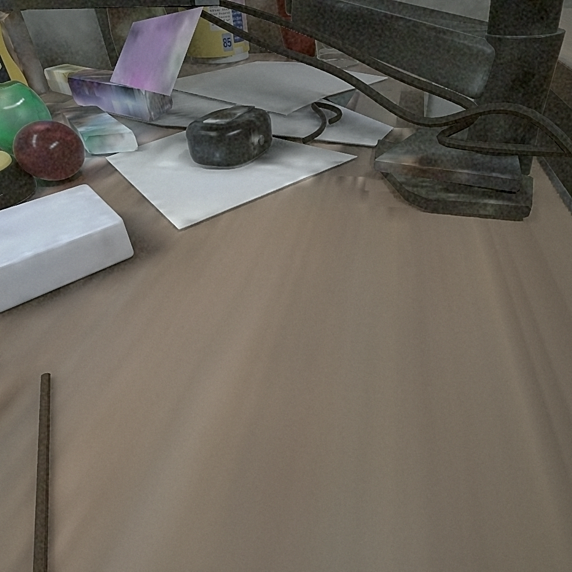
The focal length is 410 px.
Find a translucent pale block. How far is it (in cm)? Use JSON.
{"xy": [91, 130], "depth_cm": 39.9}
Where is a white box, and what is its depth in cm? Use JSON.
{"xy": [75, 223], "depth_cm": 23.7}
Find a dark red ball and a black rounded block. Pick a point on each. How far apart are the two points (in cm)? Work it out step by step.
Dark red ball: at (57, 154), depth: about 32.5 cm
Black rounded block: at (230, 130), depth: about 32.8 cm
Offset in the image plane: about 13.7 cm
Depth offset = 32.8 - 32.5 = 0.3 cm
Distance = sqrt(offset in the image plane^2 + depth offset^2) = sqrt(13.7^2 + 0.3^2) = 13.7 cm
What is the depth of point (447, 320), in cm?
19.4
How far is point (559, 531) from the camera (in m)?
0.122
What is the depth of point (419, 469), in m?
0.139
